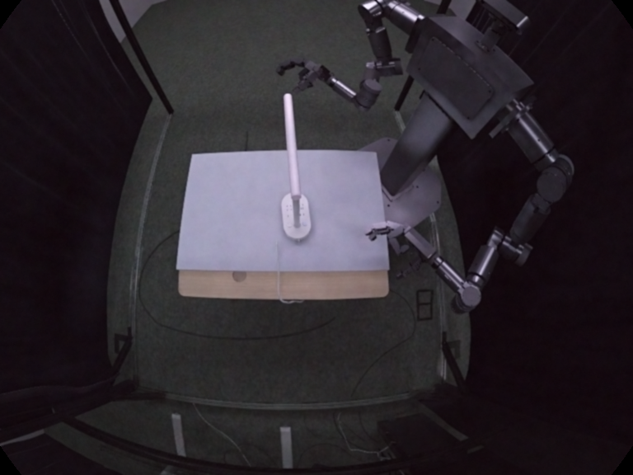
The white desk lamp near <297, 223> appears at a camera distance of 87.9 cm.
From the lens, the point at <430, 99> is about 71.6 cm away.
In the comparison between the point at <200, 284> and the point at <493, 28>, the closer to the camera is the point at <493, 28>.
